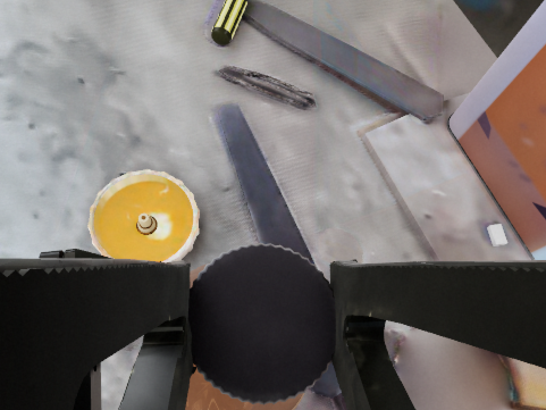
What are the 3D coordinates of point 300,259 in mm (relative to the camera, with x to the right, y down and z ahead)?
(5, 11, 81)

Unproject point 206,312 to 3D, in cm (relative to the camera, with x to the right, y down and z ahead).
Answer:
(-1.2, 2.0, 7.5)

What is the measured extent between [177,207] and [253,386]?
1.118 ft

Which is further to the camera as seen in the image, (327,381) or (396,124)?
(396,124)

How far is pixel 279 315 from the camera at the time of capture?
77mm

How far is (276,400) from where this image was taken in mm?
73

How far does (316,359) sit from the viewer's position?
7.5 cm

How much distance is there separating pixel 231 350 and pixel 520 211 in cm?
39.6

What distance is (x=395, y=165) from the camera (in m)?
0.442

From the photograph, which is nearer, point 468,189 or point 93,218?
point 93,218

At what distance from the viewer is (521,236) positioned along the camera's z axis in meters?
0.406

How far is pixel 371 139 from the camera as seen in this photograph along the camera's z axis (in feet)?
1.490

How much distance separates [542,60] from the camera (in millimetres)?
345

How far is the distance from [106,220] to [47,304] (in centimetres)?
39.3

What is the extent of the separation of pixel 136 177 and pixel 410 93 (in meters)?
0.295

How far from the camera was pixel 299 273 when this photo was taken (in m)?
0.079
